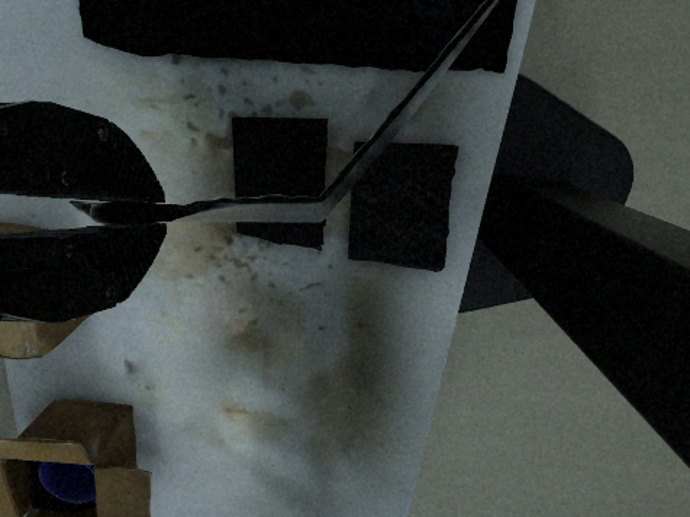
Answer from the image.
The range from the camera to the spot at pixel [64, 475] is 55.9 centimeters.
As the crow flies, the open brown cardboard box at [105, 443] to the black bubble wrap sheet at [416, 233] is 46.8 centimeters.
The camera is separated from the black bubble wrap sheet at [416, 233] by 45.8 centimeters.
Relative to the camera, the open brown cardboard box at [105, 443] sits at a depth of 51.5 centimeters.
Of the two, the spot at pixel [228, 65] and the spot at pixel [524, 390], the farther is the spot at pixel [524, 390].
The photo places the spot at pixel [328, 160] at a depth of 45.9 centimeters.
